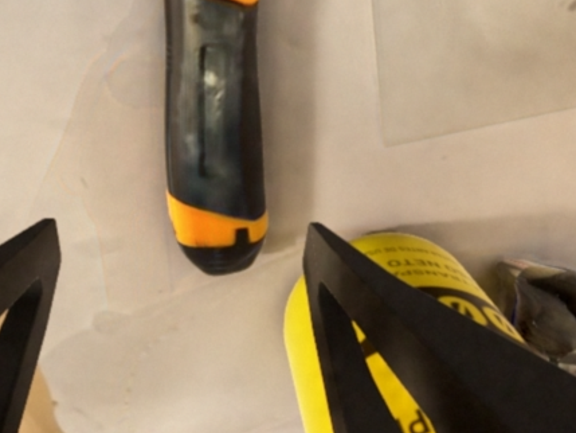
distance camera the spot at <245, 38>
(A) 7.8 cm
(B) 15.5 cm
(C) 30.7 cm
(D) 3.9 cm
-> (B) 15.5 cm
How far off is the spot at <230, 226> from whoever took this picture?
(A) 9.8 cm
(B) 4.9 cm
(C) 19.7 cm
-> (C) 19.7 cm
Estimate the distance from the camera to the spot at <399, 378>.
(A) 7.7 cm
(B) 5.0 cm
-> (A) 7.7 cm
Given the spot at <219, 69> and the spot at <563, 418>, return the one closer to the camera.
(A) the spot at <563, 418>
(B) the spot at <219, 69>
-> (A) the spot at <563, 418>
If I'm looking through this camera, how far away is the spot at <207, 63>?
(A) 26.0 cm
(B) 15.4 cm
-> (B) 15.4 cm
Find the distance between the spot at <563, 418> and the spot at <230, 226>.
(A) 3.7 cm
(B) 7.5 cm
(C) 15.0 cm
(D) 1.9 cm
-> (C) 15.0 cm
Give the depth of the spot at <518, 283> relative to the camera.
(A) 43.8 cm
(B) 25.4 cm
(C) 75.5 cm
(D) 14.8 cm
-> (B) 25.4 cm
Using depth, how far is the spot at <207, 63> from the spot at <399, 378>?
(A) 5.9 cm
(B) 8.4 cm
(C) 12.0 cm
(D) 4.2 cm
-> (C) 12.0 cm
